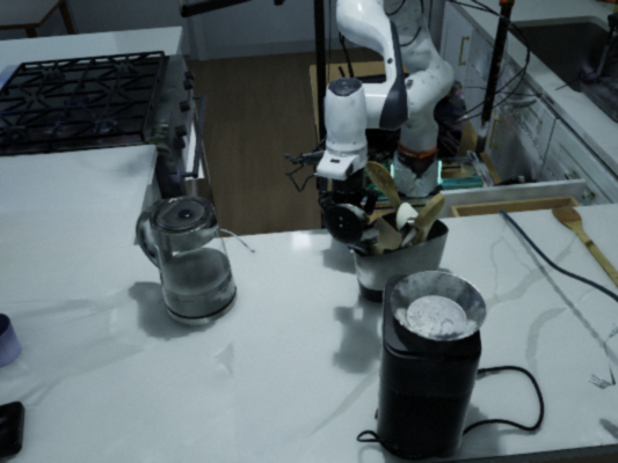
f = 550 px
Estimate the camera's range to the clear electric kettle seen at (184, 254). Answer in metres. Answer in a sentence. It's 1.04 m away.
I'm trying to figure out if the silver bowl seen at (455, 310) or pixel (485, 352) is closer to the camera. Which? Tell me briefly. The silver bowl seen at (455, 310), I think.
how far away is pixel (434, 87) from the camera in this shot
Answer in metres. Tell me briefly. Approximately 1.50 m.
Looking at this photo, what's the depth of pixel (44, 112) (metres)? Tell me briefly. Estimated at 1.90 m.
Quick one: depth of pixel (297, 247) (metres)? Tell me briefly. Depth: 1.33 m.
Measure how far the silver bowl seen at (455, 310) and the clear electric kettle seen at (184, 254) are from each other. Answer in metres. Answer in a sentence. My estimate is 0.51 m.
